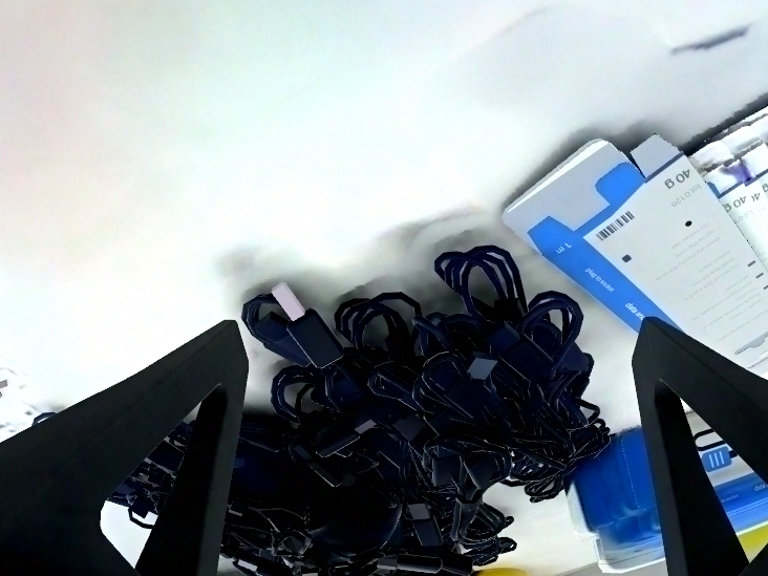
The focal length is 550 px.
(1) How far into the scene is the black coiled cable at (x=474, y=476), counting from the camera? Use centimeters.
Solution: I'd say 26.6 centimetres.
(2) Depth reading at the point at (x=596, y=412)? Use centimeters.
Solution: Maybe 30.2 centimetres.
(3) How much left-right adjustment before the fingers are lined up with the coiled cable at (x=454, y=391)? Use centimeters.
Solution: Should be 0.7 centimetres right.
